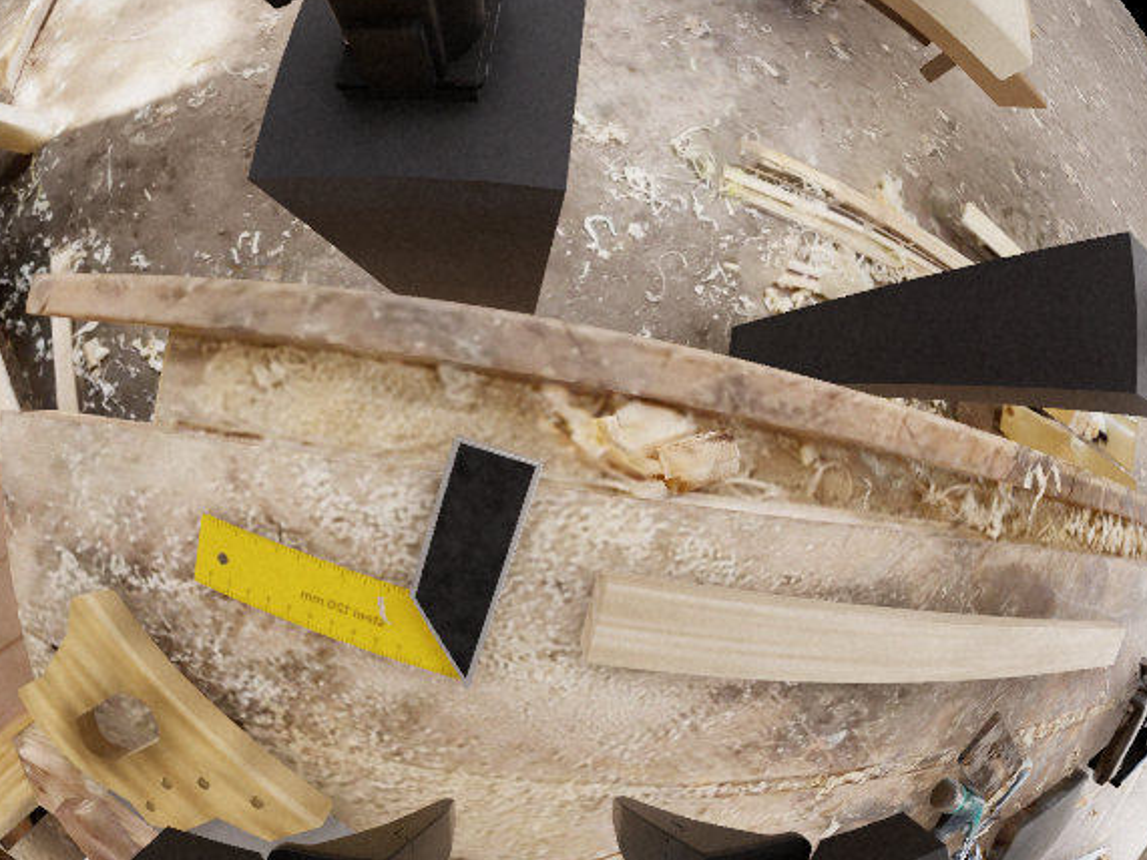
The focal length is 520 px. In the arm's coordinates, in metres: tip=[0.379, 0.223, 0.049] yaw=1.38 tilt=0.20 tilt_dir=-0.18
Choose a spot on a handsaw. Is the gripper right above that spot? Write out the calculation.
Handsaw: pixel (169, 772)
Spot straight below the gripper: (529, 711)
Offset right in the picture ≈ -0.181 m
Offset up in the picture ≈ -0.040 m
Picture right, in the arm's axes = (cos(yaw), sin(yaw)) = (cos(1.38), sin(1.38)) = (0.190, 0.982)
Picture up, in the arm's axes = (-sin(yaw), cos(yaw)) = (-0.982, 0.190)
Move = offset right × picture right + offset up × picture up = -0.181 × (0.190, 0.982) + (-0.040) × (-0.982, 0.190) = (0.005, -0.185) m
Goal = tip + move = (0.379, 0.223) + (0.005, -0.185) = (0.384, 0.038) m
Distance to move = √(0.005² + (-0.185)²) = 0.185 m
Lined up (within 0.02 m)? 0.185 ≥ 0.02, so no
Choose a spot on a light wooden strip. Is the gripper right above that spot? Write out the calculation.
Light wooden strip: pixel (947, 650)
Spot straight below the gripper: (529, 711)
Offset right in the picture ≈ 0.220 m
Offset up in the picture ≈ 0.014 m
Picture right, in the arm's axes = (cos(yaw), sin(yaw)) = (cos(1.38), sin(1.38)) = (0.190, 0.982)
Picture up, in the arm's axes = (-sin(yaw), cos(yaw)) = (-0.982, 0.190)
Move = offset right × picture right + offset up × picture up = 0.220 × (0.190, 0.982) + 0.014 × (-0.982, 0.190) = (0.028, 0.219) m
Goal = tip + move = (0.379, 0.223) + (0.028, 0.219) = (0.407, 0.442) m
Distance to move = √(0.028² + 0.219²) = 0.221 m
Lined up (within 0.02 m)? 0.221 ≥ 0.02, so no
